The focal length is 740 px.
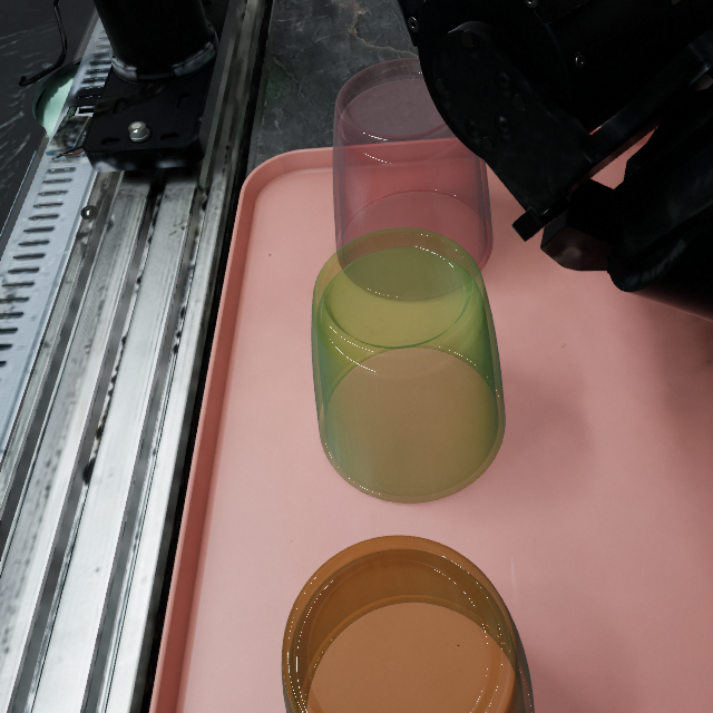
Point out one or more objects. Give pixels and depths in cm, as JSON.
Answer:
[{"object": "green glass", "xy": [402, 330], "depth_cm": 26.1}]

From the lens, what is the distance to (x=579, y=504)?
30.8 centimetres

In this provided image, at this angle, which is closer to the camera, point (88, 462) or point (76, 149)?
point (88, 462)

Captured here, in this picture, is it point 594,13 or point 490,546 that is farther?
point 490,546

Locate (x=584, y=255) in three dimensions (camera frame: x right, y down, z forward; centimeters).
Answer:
(7.3, -3.2, 23.9)

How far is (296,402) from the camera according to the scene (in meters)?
0.35

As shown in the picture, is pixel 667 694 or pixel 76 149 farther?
pixel 76 149

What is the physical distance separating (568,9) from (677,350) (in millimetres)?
208

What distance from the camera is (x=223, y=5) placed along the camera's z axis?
1.729 ft

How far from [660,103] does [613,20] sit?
2.8 centimetres

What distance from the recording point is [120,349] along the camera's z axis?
40.4 centimetres

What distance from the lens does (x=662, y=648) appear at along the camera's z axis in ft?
0.89

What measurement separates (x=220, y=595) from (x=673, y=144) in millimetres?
233

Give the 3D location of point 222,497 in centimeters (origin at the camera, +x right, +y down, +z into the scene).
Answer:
(-5.9, 6.2, 32.9)

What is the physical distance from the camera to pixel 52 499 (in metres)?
0.34

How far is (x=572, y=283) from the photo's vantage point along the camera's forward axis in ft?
1.24

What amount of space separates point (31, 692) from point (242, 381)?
159mm

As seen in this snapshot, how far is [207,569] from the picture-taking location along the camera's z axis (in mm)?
310
